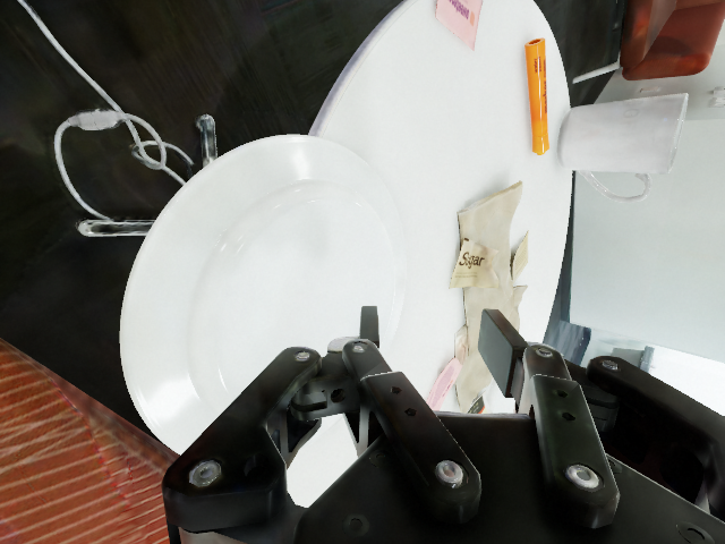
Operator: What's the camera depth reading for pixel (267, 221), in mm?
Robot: about 166 mm
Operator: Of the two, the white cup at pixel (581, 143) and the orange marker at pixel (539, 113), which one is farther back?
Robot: the white cup
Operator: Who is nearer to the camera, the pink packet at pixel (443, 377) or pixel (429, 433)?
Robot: pixel (429, 433)
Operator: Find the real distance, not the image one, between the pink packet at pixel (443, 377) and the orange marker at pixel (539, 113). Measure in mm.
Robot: about 297 mm
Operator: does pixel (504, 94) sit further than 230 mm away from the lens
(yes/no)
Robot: yes
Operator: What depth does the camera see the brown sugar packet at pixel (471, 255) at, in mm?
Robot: about 345 mm
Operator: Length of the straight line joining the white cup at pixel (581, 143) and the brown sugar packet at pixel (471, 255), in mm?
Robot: about 260 mm
